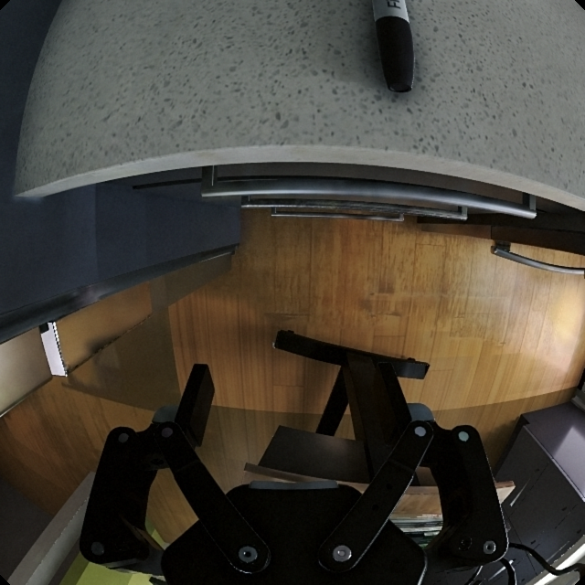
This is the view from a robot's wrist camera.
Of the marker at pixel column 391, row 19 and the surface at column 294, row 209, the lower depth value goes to the marker at pixel column 391, row 19.
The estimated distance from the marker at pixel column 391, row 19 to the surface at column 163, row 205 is 0.472 m.
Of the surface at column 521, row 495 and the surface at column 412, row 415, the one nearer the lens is the surface at column 412, row 415.
